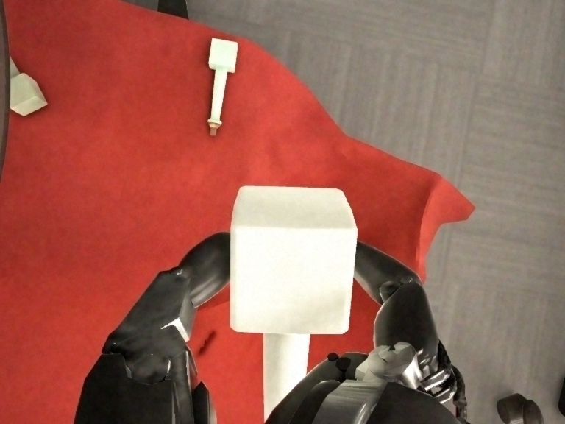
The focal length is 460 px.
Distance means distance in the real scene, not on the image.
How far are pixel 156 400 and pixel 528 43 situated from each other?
4.097 ft

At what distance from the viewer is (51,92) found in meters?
0.729

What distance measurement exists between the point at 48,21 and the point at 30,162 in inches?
9.11

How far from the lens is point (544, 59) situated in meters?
1.112

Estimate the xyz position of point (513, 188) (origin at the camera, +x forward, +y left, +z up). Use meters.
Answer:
(1.106, -0.552, 0.057)

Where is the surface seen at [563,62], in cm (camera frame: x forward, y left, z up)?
(111.8, -67.8, 36.2)

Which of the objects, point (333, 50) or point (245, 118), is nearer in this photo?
point (245, 118)

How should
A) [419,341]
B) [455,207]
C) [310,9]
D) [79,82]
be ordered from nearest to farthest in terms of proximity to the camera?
1. [419,341]
2. [79,82]
3. [455,207]
4. [310,9]

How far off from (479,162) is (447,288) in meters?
0.309

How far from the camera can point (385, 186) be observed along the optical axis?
2.989 ft

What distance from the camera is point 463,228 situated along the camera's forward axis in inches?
43.03

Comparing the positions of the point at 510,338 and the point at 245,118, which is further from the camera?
the point at 510,338

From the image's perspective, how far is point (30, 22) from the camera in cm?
73.7

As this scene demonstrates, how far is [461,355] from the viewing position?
1.095 meters

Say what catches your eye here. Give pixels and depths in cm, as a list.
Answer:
- white block-headed rod (295, 291): 15.4 cm

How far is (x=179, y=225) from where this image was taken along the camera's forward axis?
767mm

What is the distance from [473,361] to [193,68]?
2.977 ft

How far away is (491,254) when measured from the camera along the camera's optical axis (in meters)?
1.101
